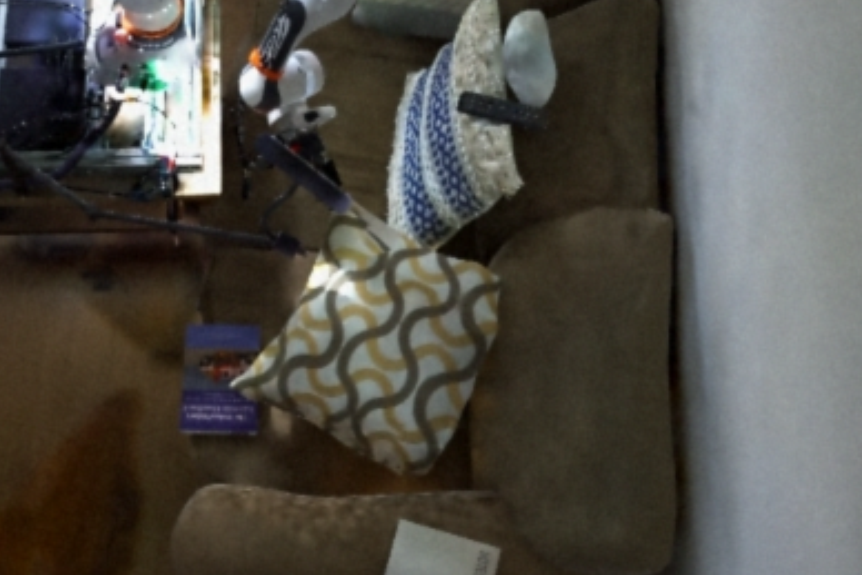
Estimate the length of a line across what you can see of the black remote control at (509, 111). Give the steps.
Actual size ≈ 17.9 cm
Opposite edges: (458, 99), (546, 121)
Size in the image = √((546 − 458)² + (121 − 99)²) = 91 px
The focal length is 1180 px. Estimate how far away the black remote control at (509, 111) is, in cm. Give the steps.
Depth = focal length × actual size ÷ size in the image = 1180 × 17.9 ÷ 91 = 232.1 cm
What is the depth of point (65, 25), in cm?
248.5
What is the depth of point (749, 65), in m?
1.995
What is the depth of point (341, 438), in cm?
231.4
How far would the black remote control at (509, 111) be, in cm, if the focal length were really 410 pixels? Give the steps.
Depth = focal length × actual size ÷ size in the image = 410 × 17.9 ÷ 91 = 80.6 cm
